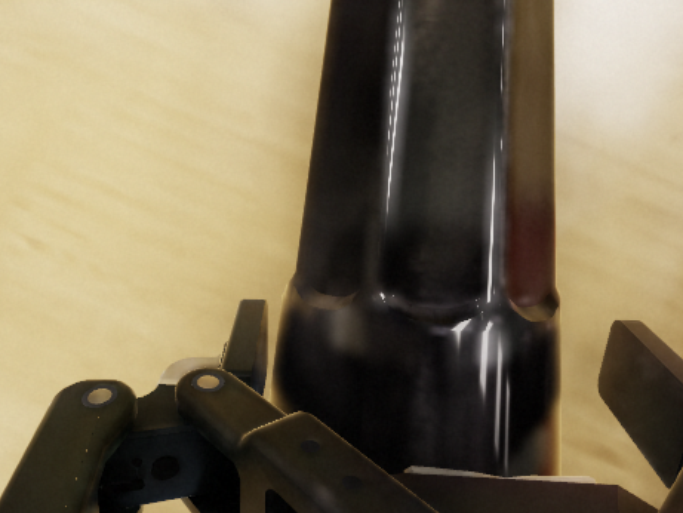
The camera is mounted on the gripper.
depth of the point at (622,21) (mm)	180
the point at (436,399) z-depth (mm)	126
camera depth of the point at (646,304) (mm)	196
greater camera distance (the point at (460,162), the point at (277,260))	point at (277,260)
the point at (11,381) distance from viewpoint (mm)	203
